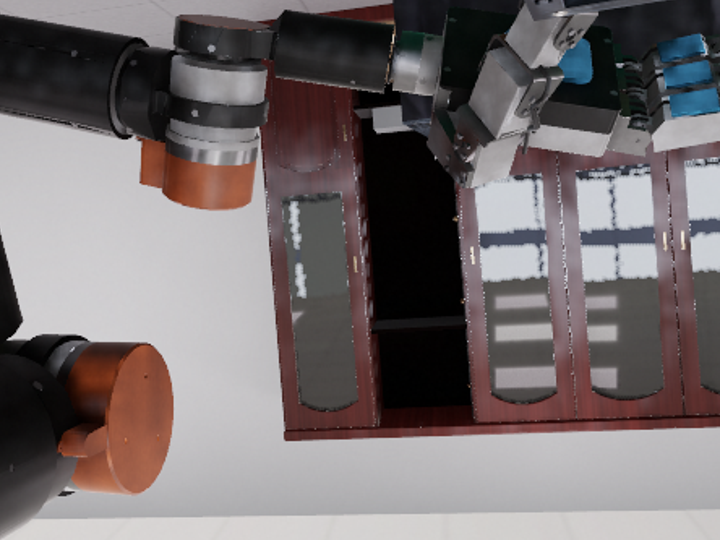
The depth of the spot at <57, 62> is 613 mm.
distance from the spot at <10, 390> to the spot at <433, 47> is roughly 367 mm
The picture puts the spot at <433, 47> at a depth of 595 mm.
The 3D distance between the spot at <367, 30> and the spot at <57, 62> comes to 223 mm.
Measured from the camera, the spot at <10, 390> is 579 mm away.
The spot at <203, 62> has a depth from the camera of 613 mm.
